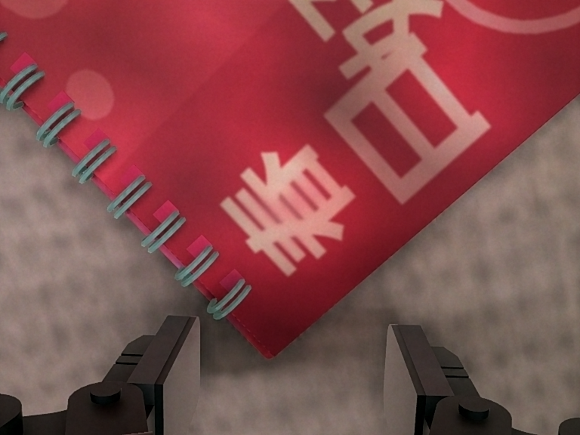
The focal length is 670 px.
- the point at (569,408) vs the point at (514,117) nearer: The point at (514,117).
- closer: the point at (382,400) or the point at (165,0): The point at (165,0).
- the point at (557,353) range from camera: 16.6cm.
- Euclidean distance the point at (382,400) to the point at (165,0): 10.8cm.
